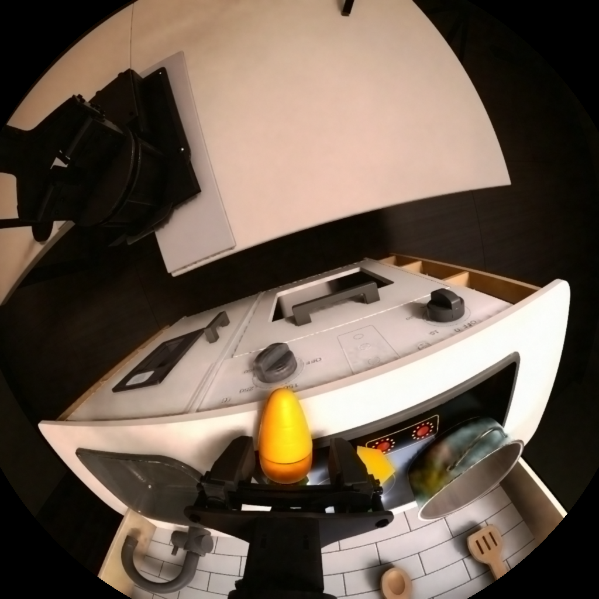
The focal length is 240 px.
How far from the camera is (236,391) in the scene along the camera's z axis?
7.98 inches

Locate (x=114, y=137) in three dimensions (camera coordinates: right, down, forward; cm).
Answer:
(-14.4, -12.6, 11.3)

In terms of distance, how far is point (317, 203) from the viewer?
0.777ft

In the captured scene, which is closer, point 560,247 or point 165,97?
point 165,97

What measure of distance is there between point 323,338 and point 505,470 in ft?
0.871

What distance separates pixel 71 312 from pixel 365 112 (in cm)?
121.2

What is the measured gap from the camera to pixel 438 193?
0.767 feet

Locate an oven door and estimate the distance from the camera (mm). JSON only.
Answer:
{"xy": [289, 312], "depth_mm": 431}

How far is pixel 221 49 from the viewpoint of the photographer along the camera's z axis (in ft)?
0.570

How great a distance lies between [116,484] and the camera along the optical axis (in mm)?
213

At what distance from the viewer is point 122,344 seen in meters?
0.734

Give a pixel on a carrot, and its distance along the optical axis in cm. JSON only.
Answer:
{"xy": [276, 440], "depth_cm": 12.4}

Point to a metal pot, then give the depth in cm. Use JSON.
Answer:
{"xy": [481, 459], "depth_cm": 11.1}

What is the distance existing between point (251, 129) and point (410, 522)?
535 mm

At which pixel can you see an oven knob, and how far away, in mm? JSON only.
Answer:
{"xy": [266, 364], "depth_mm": 201}

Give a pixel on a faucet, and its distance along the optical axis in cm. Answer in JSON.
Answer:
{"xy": [194, 540], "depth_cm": 19.2}

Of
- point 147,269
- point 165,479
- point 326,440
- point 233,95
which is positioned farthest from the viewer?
point 147,269

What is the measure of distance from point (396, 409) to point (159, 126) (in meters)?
0.363

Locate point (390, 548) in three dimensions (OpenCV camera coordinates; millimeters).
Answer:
(118, 323, 167)

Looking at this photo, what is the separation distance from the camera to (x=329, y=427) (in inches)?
6.27

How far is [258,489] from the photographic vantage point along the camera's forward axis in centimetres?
9.6

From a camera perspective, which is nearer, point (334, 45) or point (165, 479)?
point (334, 45)
